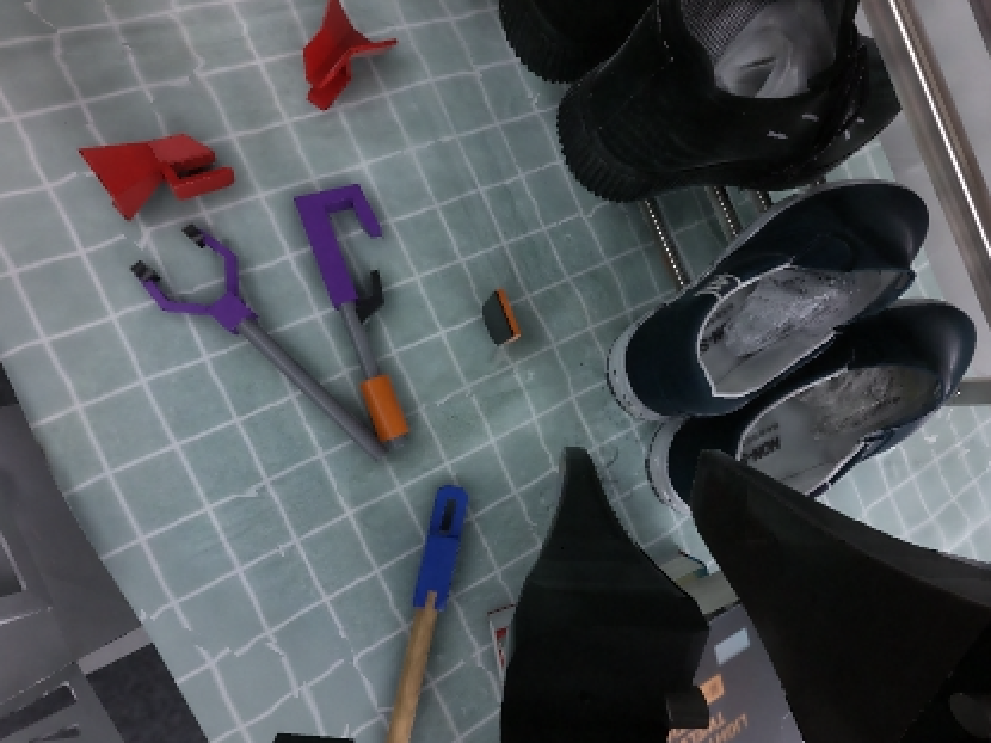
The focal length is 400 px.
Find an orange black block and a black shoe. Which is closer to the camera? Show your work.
Orange black block: pixel (505, 323), depth ≈ 27.5 cm
Black shoe: pixel (774, 75), depth ≈ 23.1 cm
Compare the depths: 23.1 < 27.5
Answer: black shoe
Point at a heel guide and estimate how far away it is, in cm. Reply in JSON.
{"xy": [337, 37], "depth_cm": 29.1}
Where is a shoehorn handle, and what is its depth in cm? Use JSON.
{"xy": [402, 715], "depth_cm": 27.4}
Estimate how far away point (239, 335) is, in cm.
27.9
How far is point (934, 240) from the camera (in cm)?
43.1
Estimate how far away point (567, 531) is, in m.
0.07
